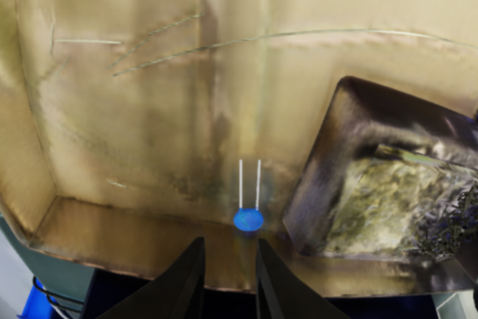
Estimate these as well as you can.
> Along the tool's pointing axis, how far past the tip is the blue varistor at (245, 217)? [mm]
Estimated 19 mm.
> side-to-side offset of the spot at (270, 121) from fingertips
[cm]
Approximately 1.4 cm to the right.
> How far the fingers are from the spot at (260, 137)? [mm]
Around 45 mm, I'd say.
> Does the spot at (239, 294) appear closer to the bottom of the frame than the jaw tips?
Yes.
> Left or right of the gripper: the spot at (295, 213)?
Right for the spot at (295, 213).
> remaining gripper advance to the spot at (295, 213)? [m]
0.012 m in the pointing direction.
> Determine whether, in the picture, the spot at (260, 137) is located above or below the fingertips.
In the picture, the spot at (260, 137) is above the fingertips.
